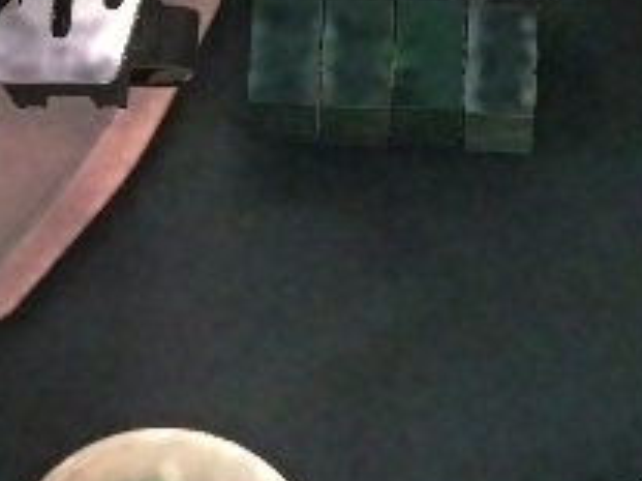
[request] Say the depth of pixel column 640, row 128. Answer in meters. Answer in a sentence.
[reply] It's 2.27m away.
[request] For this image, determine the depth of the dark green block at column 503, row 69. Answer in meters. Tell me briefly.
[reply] 2.24m.
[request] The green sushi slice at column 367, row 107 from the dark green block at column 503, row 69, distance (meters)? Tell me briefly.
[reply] About 0.04m, straight-line.
